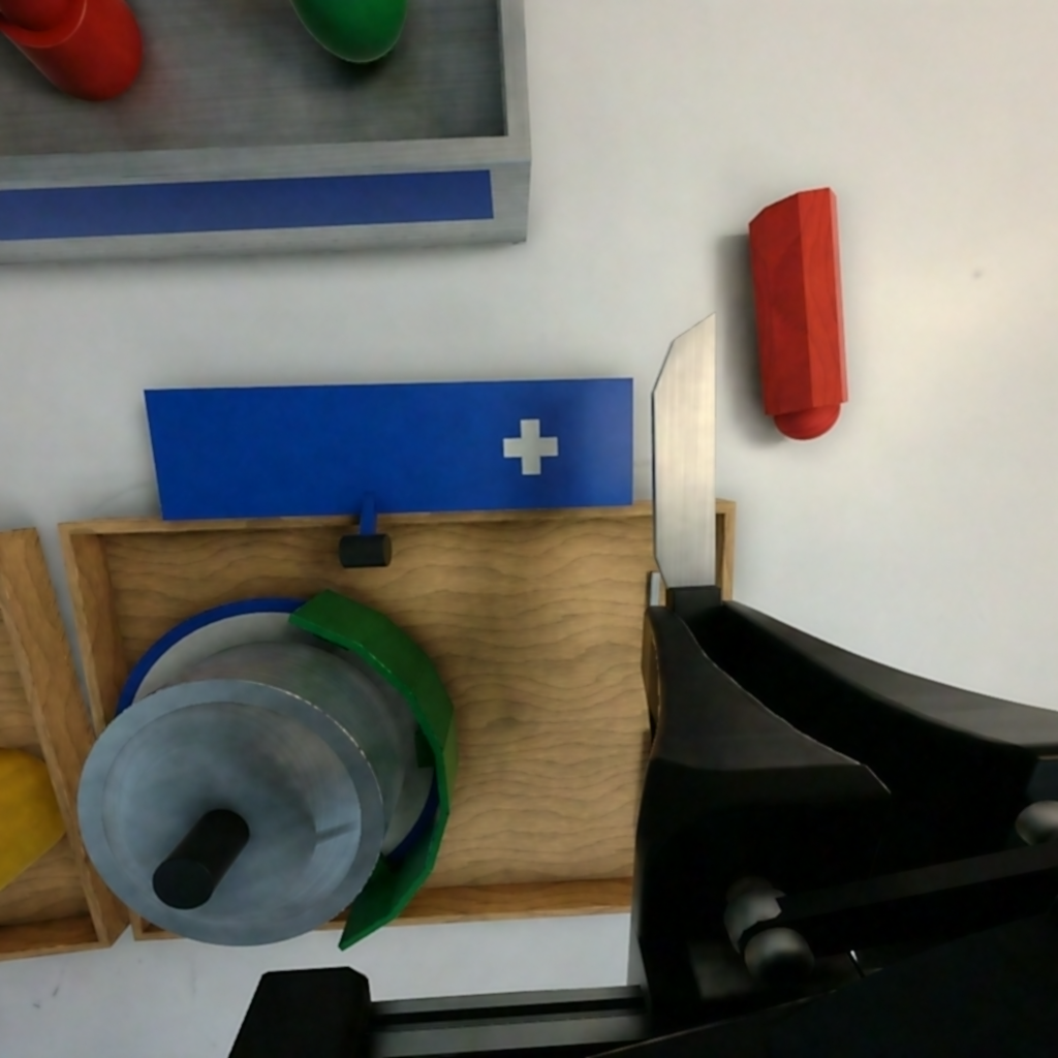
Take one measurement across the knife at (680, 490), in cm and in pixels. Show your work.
True size ≈ 1.5 cm
Opposite edges: (652, 491), (714, 490)
Apparent size = √((714 - 652)² + (491 - 490)²) = 62 px
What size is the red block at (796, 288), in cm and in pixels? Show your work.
True size ≈ 7.7 cm
Opposite edges: (791, 194), (806, 439)
Apparent size = √((806 - 791)² + (439 - 194)²) = 245 px
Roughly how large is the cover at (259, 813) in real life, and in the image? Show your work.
True size ≈ 9.4 cm
Opposite edges: (172, 678), (329, 920)
Apparent size = √((329 - 172)² + (920 - 678)²) = 288 px
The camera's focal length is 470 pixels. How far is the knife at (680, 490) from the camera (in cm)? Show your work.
Distance from the camera = focal length × true size / apparent size = 470 × 1.5 / 62 = 11.4 cm
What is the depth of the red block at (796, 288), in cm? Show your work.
Distance from the camera = focal length × true size / apparent size = 470 × 7.7 / 245 = 14.8 cm
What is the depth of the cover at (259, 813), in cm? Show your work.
Distance from the camera = focal length × true size / apparent size = 470 × 9.4 / 288 = 15.3 cm
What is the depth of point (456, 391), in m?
0.15
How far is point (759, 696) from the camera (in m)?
0.10
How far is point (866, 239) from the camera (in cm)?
17.0
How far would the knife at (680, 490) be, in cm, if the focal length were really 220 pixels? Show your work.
Distance from the camera = focal length × true size / apparent size = 220 × 1.5 / 62 = 5.3 cm
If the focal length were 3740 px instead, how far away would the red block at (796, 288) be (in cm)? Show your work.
Distance from the camera = focal length × true size / apparent size = 3740 × 7.7 / 245 = 117.5 cm
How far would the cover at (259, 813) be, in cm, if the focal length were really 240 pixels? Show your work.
Distance from the camera = focal length × true size / apparent size = 240 × 9.4 / 288 = 7.8 cm
